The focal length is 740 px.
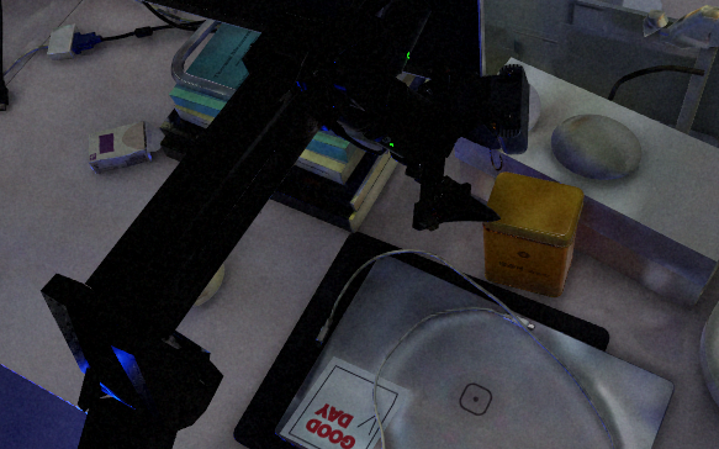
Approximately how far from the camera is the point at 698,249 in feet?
2.207

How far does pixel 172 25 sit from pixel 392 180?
426 mm

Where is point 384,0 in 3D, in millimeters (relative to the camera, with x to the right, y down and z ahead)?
(19, -175, 578)

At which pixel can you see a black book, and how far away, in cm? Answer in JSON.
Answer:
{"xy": [353, 221], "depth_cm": 86.3}

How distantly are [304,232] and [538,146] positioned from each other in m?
0.299

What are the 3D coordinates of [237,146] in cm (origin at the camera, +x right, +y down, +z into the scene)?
(-8.1, -5.2, 49.5)

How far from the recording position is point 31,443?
1.626 meters

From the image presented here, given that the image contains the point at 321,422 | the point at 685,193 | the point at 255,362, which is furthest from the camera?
the point at 255,362

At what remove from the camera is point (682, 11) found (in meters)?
0.970

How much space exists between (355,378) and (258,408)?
0.113 metres

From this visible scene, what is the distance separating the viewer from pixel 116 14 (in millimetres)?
1154

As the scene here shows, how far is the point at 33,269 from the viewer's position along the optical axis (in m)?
0.935

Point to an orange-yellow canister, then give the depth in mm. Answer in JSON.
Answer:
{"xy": [539, 270], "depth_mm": 759}

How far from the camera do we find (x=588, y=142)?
70.6 centimetres

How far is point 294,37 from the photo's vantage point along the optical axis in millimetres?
520

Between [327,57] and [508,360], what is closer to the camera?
[327,57]

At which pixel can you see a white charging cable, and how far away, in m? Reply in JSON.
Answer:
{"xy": [527, 326], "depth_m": 0.758}

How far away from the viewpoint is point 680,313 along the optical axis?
768 millimetres

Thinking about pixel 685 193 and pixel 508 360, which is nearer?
pixel 685 193

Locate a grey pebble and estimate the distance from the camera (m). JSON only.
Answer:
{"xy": [593, 138], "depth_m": 0.705}

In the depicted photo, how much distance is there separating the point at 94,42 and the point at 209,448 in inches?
25.62
